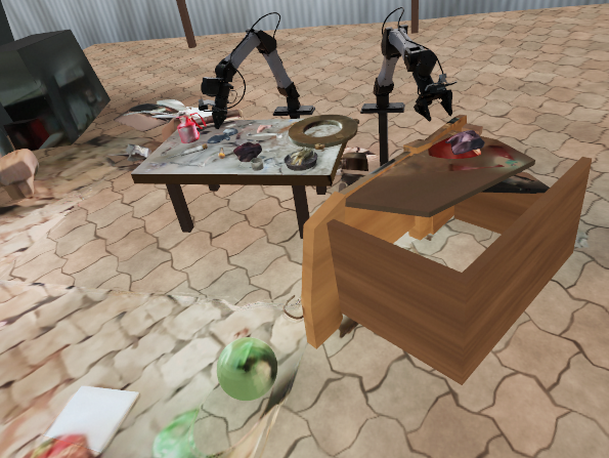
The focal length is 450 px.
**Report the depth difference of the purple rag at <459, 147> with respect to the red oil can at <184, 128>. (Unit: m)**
-0.58

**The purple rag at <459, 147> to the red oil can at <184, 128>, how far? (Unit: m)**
1.27

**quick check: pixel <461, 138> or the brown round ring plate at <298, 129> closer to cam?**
pixel <461, 138>

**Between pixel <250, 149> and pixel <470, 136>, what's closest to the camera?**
pixel <470, 136>

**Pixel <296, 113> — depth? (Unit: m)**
2.33

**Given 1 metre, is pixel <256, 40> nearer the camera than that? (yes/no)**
no

